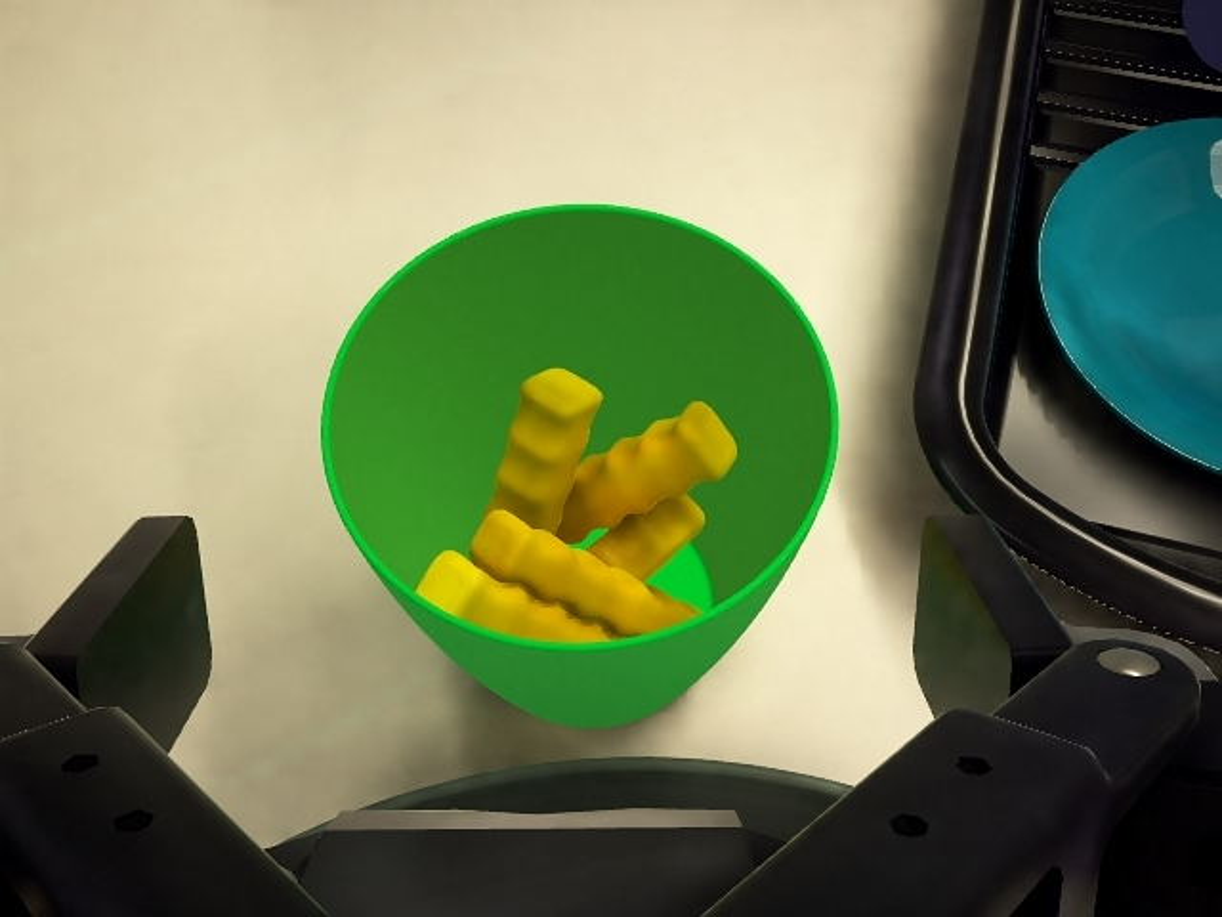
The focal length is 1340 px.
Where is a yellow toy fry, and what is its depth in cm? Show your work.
Pixel: (621, 478)
Opposite edges: (619, 439), (652, 506)
Apparent size = √((652 − 619)² + (506 − 439)²) = 75 px
Actual size ≈ 1.4 cm
Distance = focal length × actual size / apparent size = 1340 × 1.4 / 75 = 25.0 cm
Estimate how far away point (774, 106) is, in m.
0.34
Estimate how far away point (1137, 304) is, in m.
0.30
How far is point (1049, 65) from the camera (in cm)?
33.8
